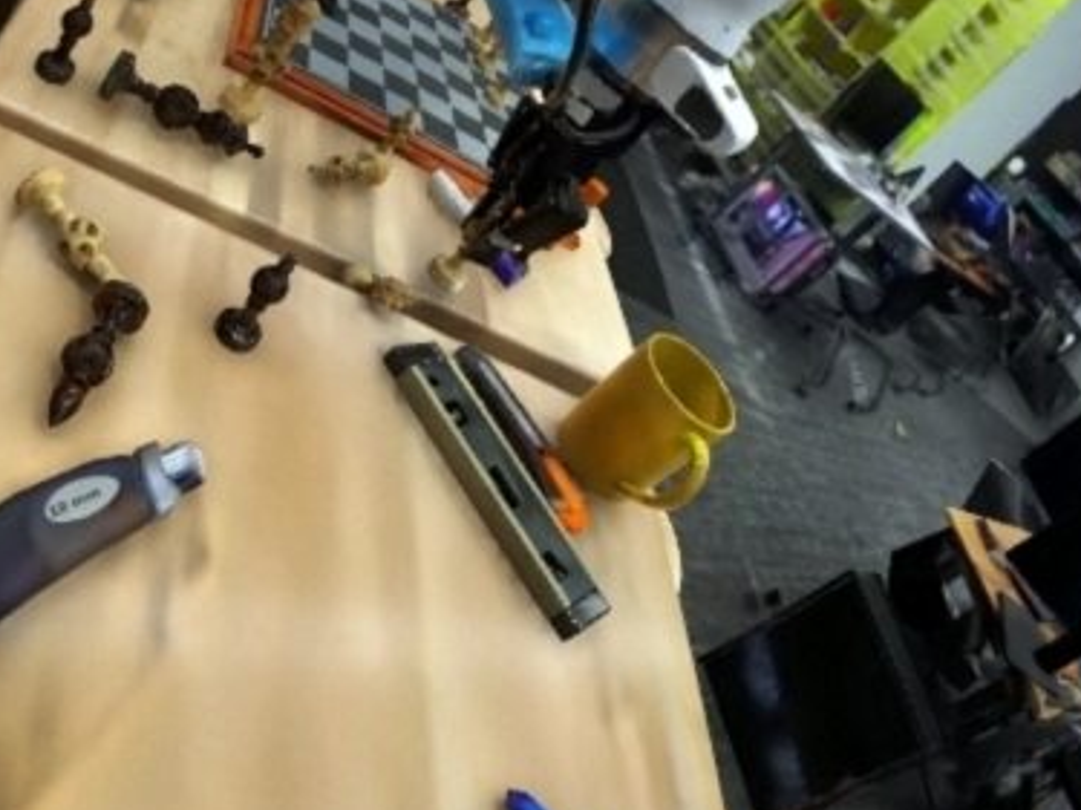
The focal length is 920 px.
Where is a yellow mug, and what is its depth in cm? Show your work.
Pixel: (670, 381)
Opposite edges: (591, 492), (714, 369)
Span in pixels = sqrt((714 - 591)^2 + (492 - 369)^2) = 174 px
Real span ≈ 12.8 cm
Depth = focal length * real span / span in pixels = 920 * 12.8 / 174 = 67.7 cm
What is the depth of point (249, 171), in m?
0.636
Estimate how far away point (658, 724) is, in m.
0.531
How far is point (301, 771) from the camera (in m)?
0.375
